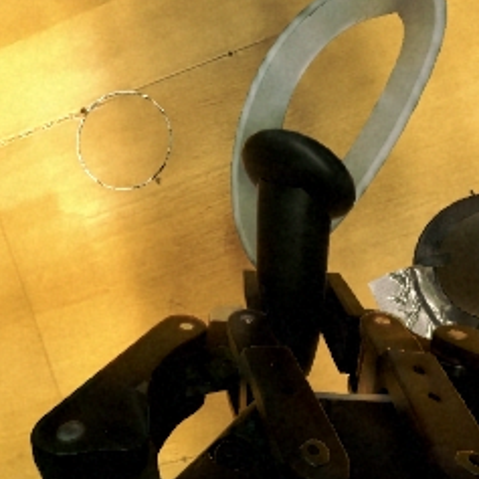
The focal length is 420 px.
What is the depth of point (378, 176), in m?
0.320
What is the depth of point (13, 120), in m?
0.363
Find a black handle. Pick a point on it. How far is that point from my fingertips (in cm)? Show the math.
Where the fingertips would meet: at (285, 294), depth ≈ 17.1 cm
Black handle: at (265, 180), depth ≈ 14.0 cm
Forward = object depth − fingertip depth = 14.0 − 17.1 = -3.1 cm
Right of the fingertips ≈ -1.4 cm
Down from the fingertips ≈ -3.9 cm
Distance = √(forward² + right² + down²) = √((-3.1)² + (-1.4)² + (-3.9)²) = 5.2 cm
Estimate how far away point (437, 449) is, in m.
0.073
